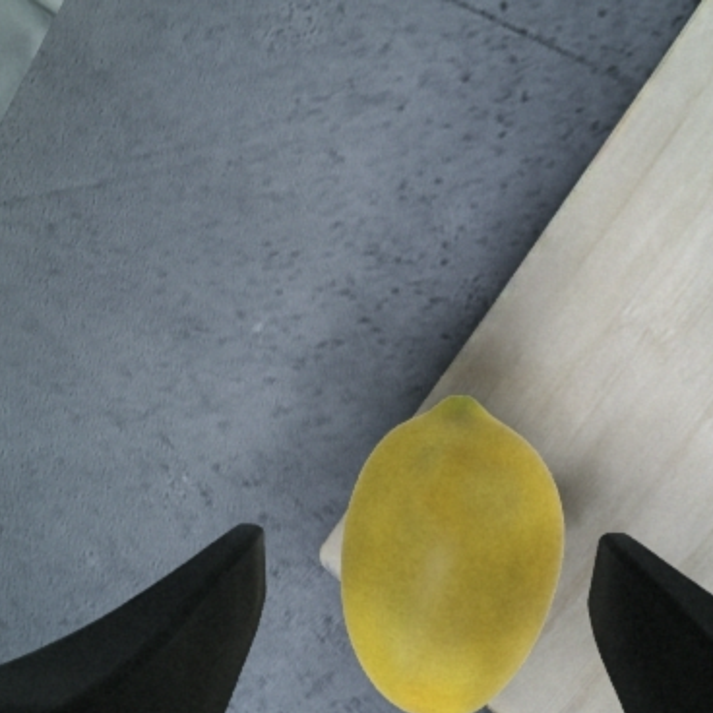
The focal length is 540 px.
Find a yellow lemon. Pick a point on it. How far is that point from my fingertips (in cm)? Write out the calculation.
Where the fingertips would meet: pixel (427, 561), depth ≈ 12.2 cm
Yellow lemon: pixel (436, 518), depth ≈ 12.2 cm
Forward = object depth - fingertip depth = 12.2 - 12.2 = 0.0 cm
Right of the fingertips ≈ 0.2 cm
Down from the fingertips ≈ -1.0 cm
Distance = √(forward² + right² + down²) = √(0.0² + 0.2² + (-1.0)²) = 1.0 cm
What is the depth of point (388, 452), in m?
0.136
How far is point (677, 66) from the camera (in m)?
0.171
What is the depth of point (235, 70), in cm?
24.2
